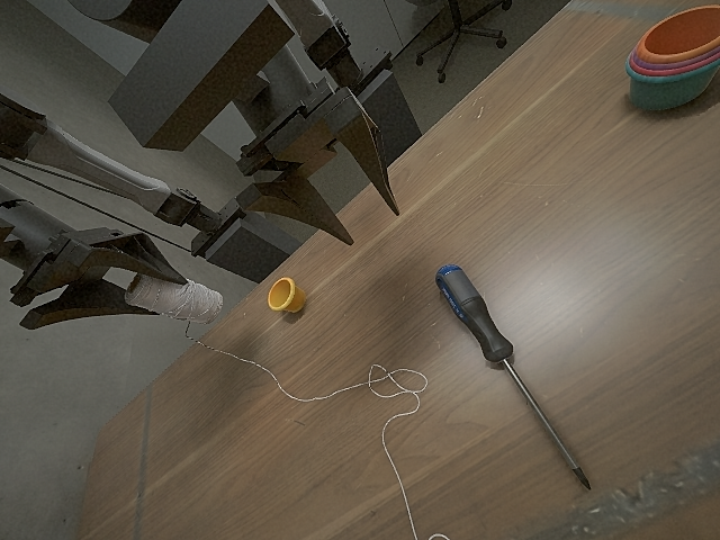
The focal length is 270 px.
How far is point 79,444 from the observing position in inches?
24.74

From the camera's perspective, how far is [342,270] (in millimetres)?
438

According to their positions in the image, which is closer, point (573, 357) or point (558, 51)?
point (573, 357)

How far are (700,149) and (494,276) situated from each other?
21.0cm

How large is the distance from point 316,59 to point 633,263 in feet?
2.011

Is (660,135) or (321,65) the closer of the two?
(660,135)

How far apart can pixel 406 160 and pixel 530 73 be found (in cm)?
20.4

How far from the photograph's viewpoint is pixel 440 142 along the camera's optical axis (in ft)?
1.420

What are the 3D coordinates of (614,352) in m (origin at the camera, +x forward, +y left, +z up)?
(0.230, -0.215, -0.070)

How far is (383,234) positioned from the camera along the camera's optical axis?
1.383 feet

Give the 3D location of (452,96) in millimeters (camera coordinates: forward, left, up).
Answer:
(1729, -589, 1102)

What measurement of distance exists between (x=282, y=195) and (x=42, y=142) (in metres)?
0.525

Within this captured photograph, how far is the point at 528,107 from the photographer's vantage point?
37.1cm

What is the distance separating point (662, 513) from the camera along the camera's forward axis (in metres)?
0.186

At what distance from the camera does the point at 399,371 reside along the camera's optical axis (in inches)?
12.71

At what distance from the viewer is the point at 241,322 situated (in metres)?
0.529

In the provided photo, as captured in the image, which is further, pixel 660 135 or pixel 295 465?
pixel 295 465
